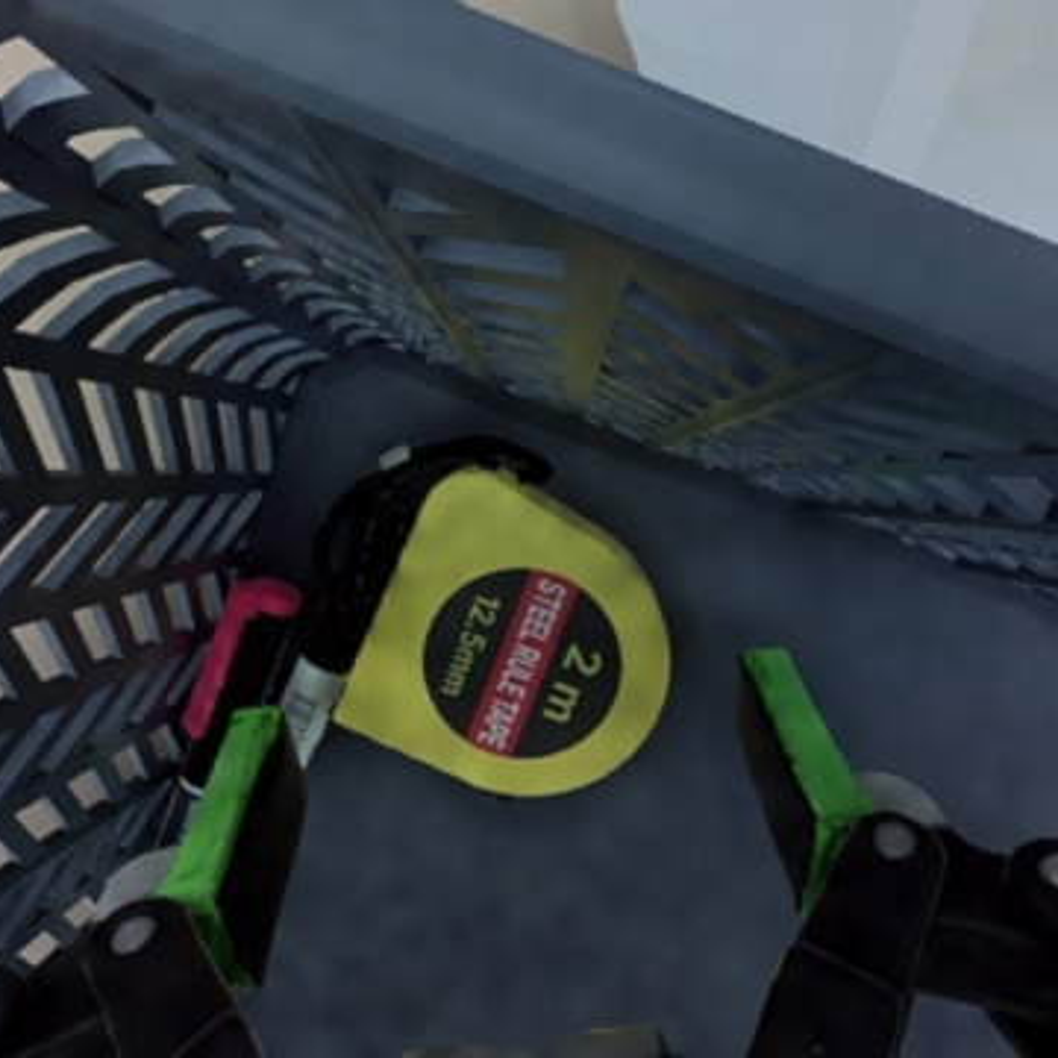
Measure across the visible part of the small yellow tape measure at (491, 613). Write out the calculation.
Real span ~ 7.2 cm
Edges: (473, 435), (510, 801)
Span in pixels = sqrt((510 - 473)**2 + (801 - 435)**2) = 368 px
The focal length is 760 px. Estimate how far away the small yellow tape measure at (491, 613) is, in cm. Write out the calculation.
Distance = focal length * real span / span in pixels = 760 * 7.2 / 368 = 14.9 cm
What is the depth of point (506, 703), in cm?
14.6
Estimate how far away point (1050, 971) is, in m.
0.091
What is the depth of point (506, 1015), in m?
0.180
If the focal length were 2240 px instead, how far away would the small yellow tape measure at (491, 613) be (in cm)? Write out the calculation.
Distance = focal length * real span / span in pixels = 2240 * 7.2 / 368 = 43.8 cm
